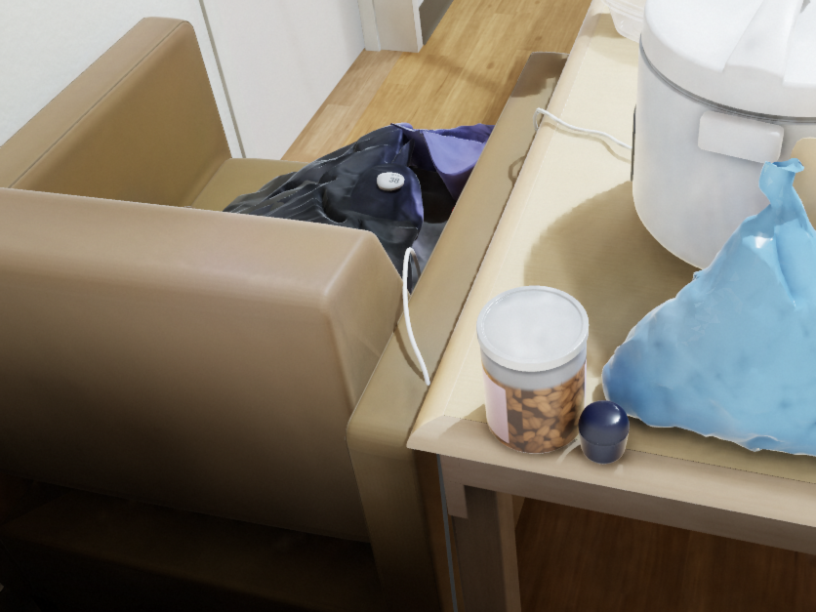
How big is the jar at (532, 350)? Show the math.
Real size: about 13.9 cm
Edges: (532, 286), (532, 453)
Size in pixels = 453 - 286 = 167 px
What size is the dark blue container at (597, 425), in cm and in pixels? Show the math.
Real size: about 5.2 cm
Edges: (603, 400), (603, 463)
Size in pixels = 463 - 400 = 63 px
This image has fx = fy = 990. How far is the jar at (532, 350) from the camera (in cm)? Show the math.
Depth = focal length * real size / size in pixels = 990 * 13.9 / 167 = 82.4 cm
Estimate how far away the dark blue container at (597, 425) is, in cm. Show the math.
Depth = focal length * real size / size in pixels = 990 * 5.2 / 63 = 81.7 cm
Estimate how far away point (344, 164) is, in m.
1.458
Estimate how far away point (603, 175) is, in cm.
110.3
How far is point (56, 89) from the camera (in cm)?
147.4
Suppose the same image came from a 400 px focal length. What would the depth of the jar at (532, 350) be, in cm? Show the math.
Depth = focal length * real size / size in pixels = 400 * 13.9 / 167 = 33.3 cm
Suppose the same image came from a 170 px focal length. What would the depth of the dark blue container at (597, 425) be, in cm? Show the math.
Depth = focal length * real size / size in pixels = 170 * 5.2 / 63 = 14.0 cm
